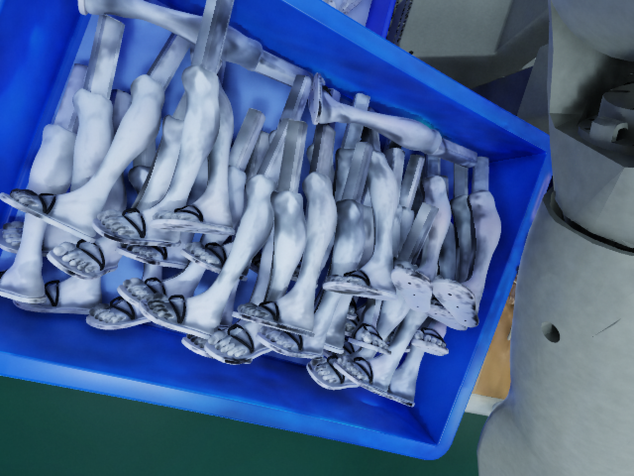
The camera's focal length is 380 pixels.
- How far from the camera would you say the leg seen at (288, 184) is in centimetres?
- Approx. 44.3 cm
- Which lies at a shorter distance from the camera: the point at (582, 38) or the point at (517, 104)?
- The point at (582, 38)
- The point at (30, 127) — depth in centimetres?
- Approx. 45.5 cm
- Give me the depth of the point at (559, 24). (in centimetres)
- Approx. 15.9 cm
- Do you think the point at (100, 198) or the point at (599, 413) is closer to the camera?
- The point at (599, 413)
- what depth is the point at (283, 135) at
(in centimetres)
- Approx. 46.8 cm
